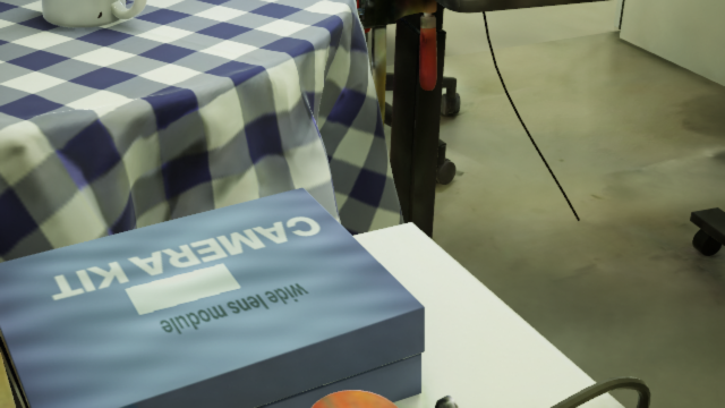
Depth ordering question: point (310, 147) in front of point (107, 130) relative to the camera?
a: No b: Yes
a
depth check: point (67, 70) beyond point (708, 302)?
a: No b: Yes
a
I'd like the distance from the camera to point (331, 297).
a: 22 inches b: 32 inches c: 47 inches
a
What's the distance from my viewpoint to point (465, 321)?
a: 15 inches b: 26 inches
b
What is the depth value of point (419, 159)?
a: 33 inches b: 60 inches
b
